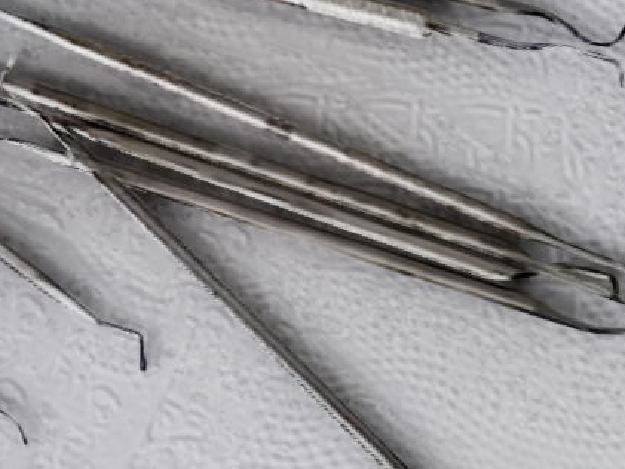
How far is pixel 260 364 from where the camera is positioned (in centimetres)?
61.1

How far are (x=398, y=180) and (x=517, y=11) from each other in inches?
1.86

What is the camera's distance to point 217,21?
2.086ft

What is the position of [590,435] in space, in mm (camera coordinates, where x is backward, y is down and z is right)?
(-598, 42, 59)

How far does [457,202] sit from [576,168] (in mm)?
27

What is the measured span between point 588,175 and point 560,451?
62mm

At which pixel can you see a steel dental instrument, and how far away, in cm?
[429,25], 62.4 cm

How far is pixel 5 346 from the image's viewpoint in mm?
619

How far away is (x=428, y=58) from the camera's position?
2.058ft

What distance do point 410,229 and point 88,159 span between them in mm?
74

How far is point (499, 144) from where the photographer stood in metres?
0.62

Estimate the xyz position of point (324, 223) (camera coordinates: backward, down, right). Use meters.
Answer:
(-0.619, -0.002, 0.003)

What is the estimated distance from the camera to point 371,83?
24.69 inches

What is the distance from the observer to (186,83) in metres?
0.63

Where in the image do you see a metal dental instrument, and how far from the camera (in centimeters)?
(168, 132), 62.5 centimeters

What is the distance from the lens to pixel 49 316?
0.62m
